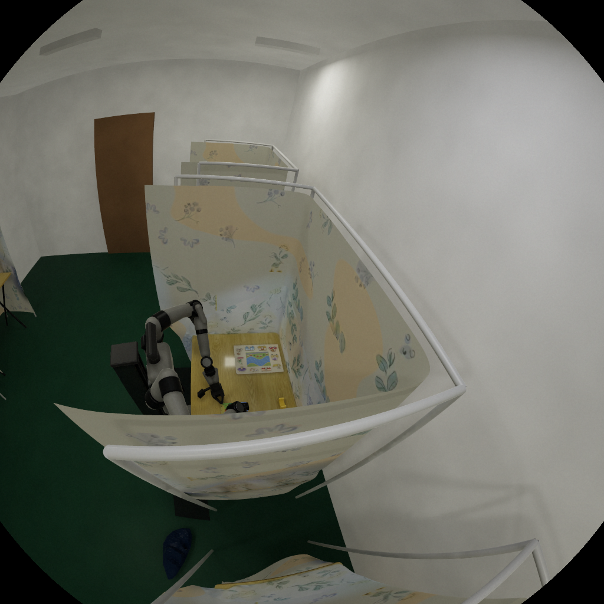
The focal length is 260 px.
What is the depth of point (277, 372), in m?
1.550
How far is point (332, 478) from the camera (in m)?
0.968
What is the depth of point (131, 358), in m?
0.860
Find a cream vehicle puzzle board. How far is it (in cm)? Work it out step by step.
Pixel: (260, 360)
Endpoints: (234, 360), (280, 358)
Size in the image = sqrt((280 - 234)^2 + (360 - 358)^2) = 46 px
Physical size: about 29.6 cm
Depth = focal length * physical size / size in the image = 260 * 29.6 / 46 = 167.3 cm
